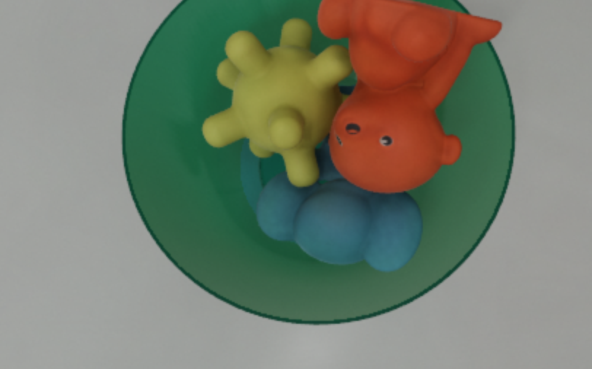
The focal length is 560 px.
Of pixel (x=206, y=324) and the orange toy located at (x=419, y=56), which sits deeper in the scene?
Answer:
pixel (x=206, y=324)
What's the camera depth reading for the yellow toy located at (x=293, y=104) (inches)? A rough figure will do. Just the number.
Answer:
9
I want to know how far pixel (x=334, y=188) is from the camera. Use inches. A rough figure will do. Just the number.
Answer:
10
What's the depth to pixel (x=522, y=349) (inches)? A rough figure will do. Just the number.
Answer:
11
